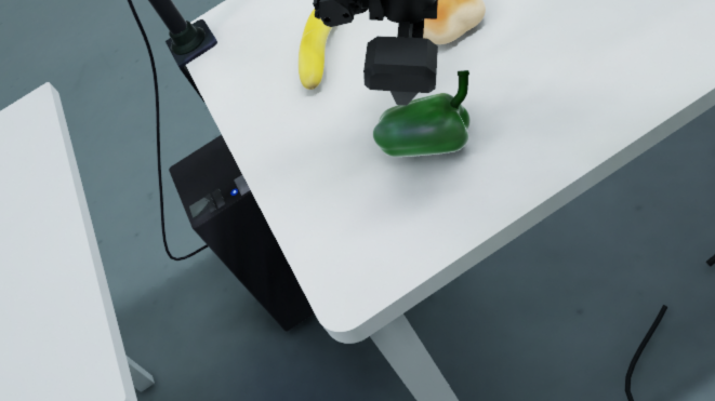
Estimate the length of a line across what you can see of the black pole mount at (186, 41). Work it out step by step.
True span ≈ 6.6 cm
Opposite edges: (171, 52), (209, 28)
Apparent span = √((209 − 171)² + (52 − 28)²) = 45 px
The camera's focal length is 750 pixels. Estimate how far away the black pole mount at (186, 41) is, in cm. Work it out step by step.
Distance from the camera = focal length × true span ÷ apparent span = 750 × 6.6 ÷ 45 = 110.0 cm
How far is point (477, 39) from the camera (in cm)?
87.6
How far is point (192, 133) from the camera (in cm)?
214.8
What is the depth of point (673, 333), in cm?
130.1
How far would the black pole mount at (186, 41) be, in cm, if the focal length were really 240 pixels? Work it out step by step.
Distance from the camera = focal length × true span ÷ apparent span = 240 × 6.6 ÷ 45 = 35.2 cm
